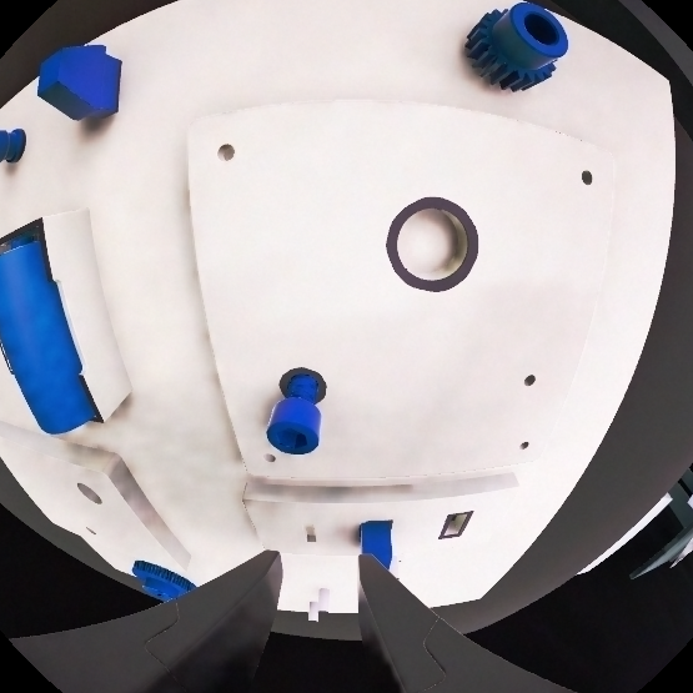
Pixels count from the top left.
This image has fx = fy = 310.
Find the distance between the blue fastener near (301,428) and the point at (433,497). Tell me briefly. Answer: Straight line: 74 millimeters.
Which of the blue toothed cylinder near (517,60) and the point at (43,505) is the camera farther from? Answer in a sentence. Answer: The point at (43,505), it's more distant.
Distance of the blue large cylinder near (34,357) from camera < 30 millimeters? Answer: no
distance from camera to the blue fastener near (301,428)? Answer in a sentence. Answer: Its depth is about 66 millimeters.
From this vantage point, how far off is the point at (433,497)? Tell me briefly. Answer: About 109 millimeters from the camera.
